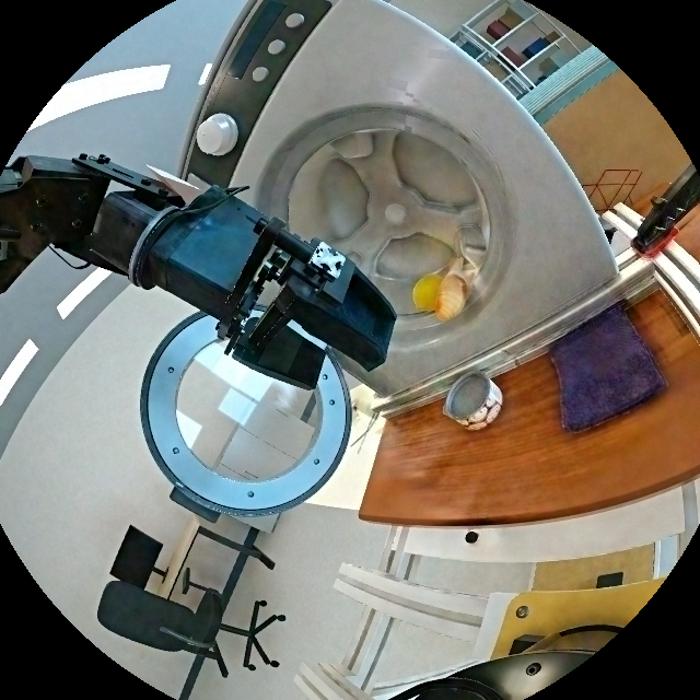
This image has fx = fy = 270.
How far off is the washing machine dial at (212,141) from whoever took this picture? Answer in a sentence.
From the viewpoint of this photo, the washing machine dial at (212,141) is 7.5 inches away.

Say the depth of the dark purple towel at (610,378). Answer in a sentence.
Looking through the camera, the dark purple towel at (610,378) is about 6.1 inches away.

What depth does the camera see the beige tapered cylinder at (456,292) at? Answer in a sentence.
The estimated depth of the beige tapered cylinder at (456,292) from the camera is 10.0 inches.

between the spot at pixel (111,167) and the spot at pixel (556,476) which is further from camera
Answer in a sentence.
Ranking the spot at pixel (111,167) and the spot at pixel (556,476) by depth, the farther comes out as the spot at pixel (556,476).

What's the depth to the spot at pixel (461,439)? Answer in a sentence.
Looking through the camera, the spot at pixel (461,439) is about 11.6 inches away.

